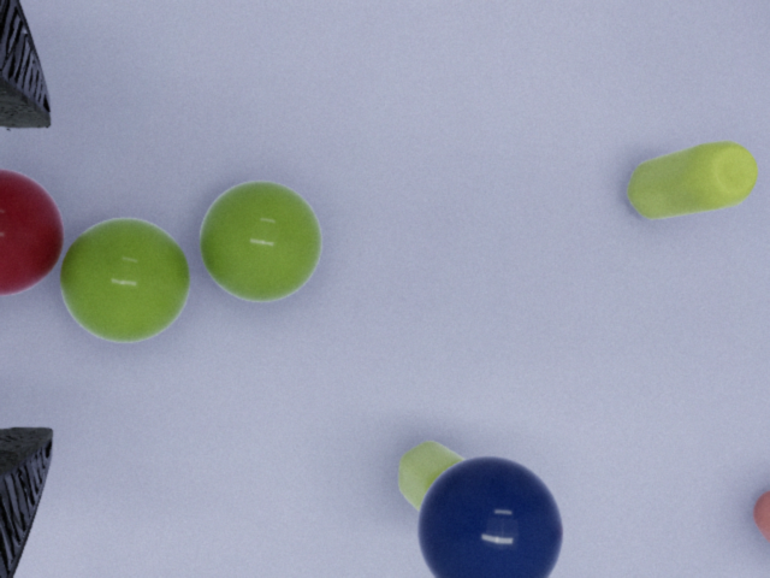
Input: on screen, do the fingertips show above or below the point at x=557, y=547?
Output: above
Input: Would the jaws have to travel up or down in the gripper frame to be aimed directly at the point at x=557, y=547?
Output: down
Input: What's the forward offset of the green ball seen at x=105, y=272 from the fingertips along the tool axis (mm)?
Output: 41 millimeters
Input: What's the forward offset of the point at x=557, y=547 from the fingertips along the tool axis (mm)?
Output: 26 millimeters
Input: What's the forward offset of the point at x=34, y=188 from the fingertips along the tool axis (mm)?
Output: 45 millimeters
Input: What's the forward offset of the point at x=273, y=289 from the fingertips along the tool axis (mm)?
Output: 60 millimeters
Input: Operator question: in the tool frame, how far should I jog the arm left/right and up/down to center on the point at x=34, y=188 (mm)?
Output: 25 millimeters left and 24 millimeters up
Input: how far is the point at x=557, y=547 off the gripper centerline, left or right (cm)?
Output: 11.1 centimeters right
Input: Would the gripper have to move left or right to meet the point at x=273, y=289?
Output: right
